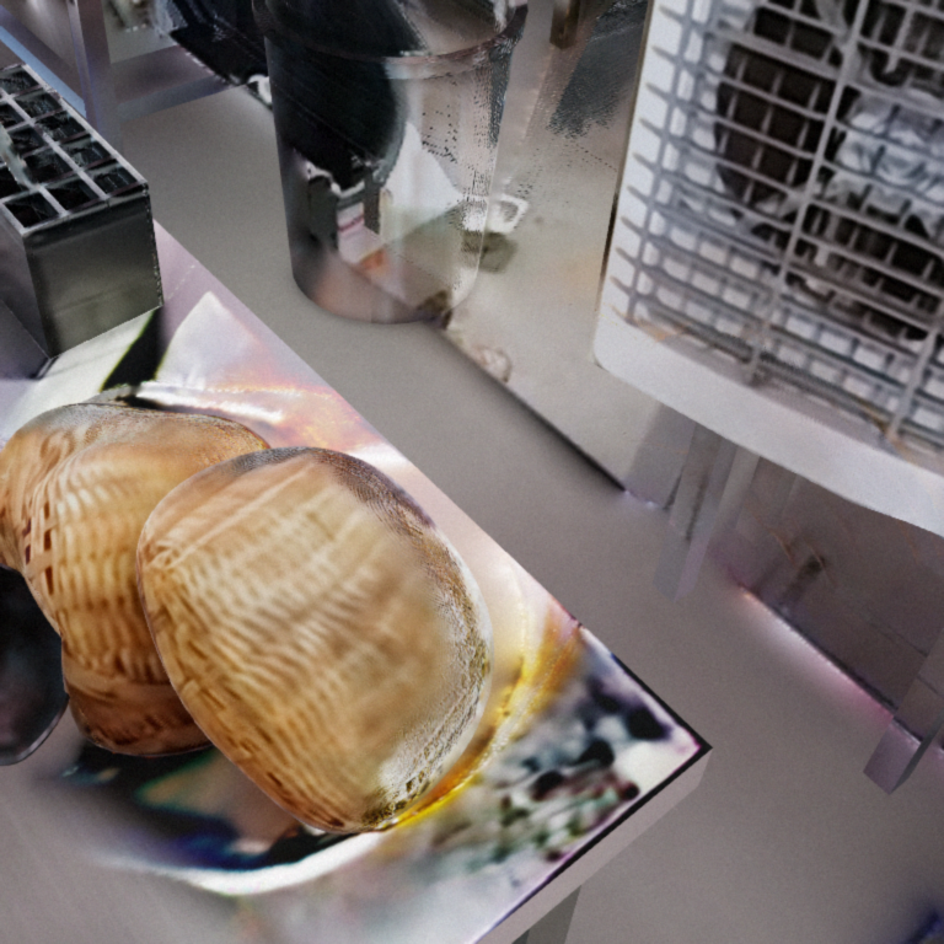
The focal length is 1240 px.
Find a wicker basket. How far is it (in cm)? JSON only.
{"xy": [252, 586], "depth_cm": 52.2}
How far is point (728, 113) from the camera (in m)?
1.038
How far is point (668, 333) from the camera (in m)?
1.215
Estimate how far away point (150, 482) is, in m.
0.578
